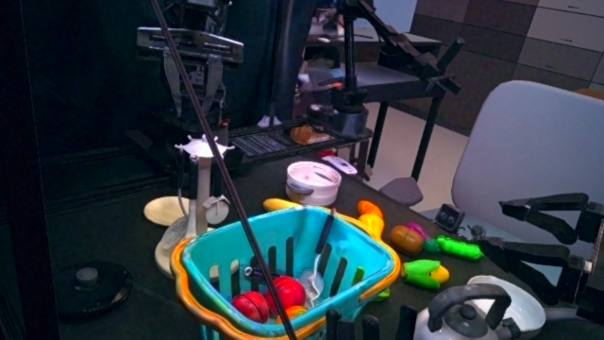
The range from the camera to the white pot at (306,181) is 98.9 cm.
From the lens, the spot at pixel (145,270) is about 65.2 cm away.
For the spot at pixel (38,46) versus the kettle lid at (461,324), the deeper object is the spot at pixel (38,46).
The distance between the lens and the black toy pot lid at (90,289) is 57.6 cm.
Of the spot at pixel (314,290) and the spot at pixel (522,253), the camera is closer to the spot at pixel (522,253).
Between the spot at pixel (157,94) and the spot at pixel (561,293), the one more in the foreground is the spot at pixel (561,293).
Judging by eye, the spot at pixel (149,18) is 100.9 cm from the camera.
